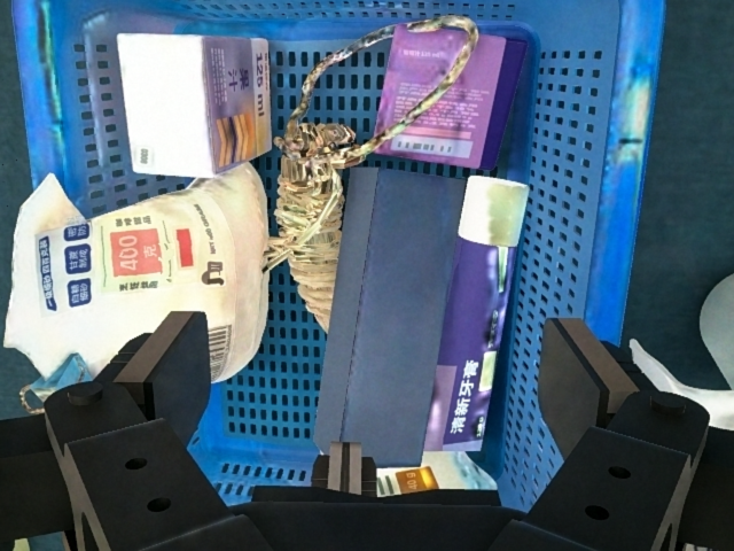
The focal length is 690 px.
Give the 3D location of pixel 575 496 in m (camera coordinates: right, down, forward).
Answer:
(0.023, 0.024, 0.075)

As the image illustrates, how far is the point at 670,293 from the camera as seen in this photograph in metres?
0.401

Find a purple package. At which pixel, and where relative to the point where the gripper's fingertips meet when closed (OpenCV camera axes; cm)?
(470,115), offset (5.0, -9.6, 18.6)

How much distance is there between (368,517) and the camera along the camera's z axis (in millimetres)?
80

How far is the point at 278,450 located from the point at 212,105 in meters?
0.246

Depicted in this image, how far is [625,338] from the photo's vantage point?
0.412m

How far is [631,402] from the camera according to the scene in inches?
4.19

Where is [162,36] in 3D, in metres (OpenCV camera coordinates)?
(-0.091, -0.106, 0.305)

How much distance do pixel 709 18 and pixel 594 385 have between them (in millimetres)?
316

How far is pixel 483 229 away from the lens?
1.177 ft

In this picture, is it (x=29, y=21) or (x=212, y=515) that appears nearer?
(x=212, y=515)

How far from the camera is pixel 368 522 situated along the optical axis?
0.079 metres

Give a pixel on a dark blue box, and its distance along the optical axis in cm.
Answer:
(392,296), 35.5 cm

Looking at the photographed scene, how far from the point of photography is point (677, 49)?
0.362 metres

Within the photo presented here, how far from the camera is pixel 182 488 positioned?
0.247 feet

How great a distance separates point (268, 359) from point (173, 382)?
12.68 inches

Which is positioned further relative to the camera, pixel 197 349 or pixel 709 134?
pixel 709 134

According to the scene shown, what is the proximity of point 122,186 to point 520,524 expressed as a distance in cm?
40.4

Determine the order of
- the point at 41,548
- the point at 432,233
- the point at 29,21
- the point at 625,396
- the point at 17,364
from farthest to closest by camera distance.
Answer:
the point at 41,548 > the point at 17,364 > the point at 432,233 > the point at 29,21 > the point at 625,396
